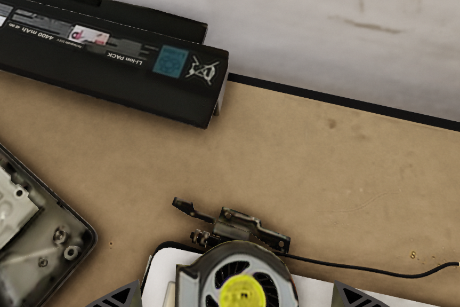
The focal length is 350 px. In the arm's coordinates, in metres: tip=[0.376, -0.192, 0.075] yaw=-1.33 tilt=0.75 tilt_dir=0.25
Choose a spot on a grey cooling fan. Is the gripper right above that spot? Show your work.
Grey cooling fan: pixel (243, 302)
Going straight down, the gripper lands at: (235, 293)
Gap right in the picture ≈ 0.003 m
Gap up in the picture ≈ -0.004 m
Picture right, in the arm's axes = (cos(yaw), sin(yaw)) = (cos(-1.33), sin(-1.33)) = (0.238, -0.971)
Picture up, in the arm's axes = (-sin(yaw), cos(yaw)) = (0.971, 0.238)
Move = gap right * picture right + gap up * picture up = 0.003 * (0.238, -0.971) + (-0.004) * (0.971, 0.238) = (-0.003, -0.004) m
New position = tip + move = (0.376, -0.192) + (-0.003, -0.004) = (0.373, -0.196) m
Distance to move = sqrt((-0.003)^2 + (-0.004)^2) = 0.005 m
Lined up (within 0.02 m)? 0.005 < 0.02, so yes
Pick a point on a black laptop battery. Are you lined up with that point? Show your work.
Black laptop battery: pixel (124, 61)
Going straight down, the gripper lands at: (235, 293)
Gap right in the picture ≈ -0.056 m
Gap up in the picture ≈ 0.104 m
Picture right, in the arm's axes = (cos(yaw), sin(yaw)) = (cos(-1.33), sin(-1.33)) = (0.238, -0.971)
Picture up, in the arm's axes = (-sin(yaw), cos(yaw)) = (0.971, 0.238)
Move = gap right * picture right + gap up * picture up = -0.056 * (0.238, -0.971) + 0.104 * (0.971, 0.238) = (0.088, 0.079) m
New position = tip + move = (0.376, -0.192) + (0.088, 0.079) = (0.464, -0.113) m
Distance to move = sqrt(0.088^2 + 0.079^2) = 0.118 m
Lined up (within 0.02 m)? 0.118 >= 0.02, so no
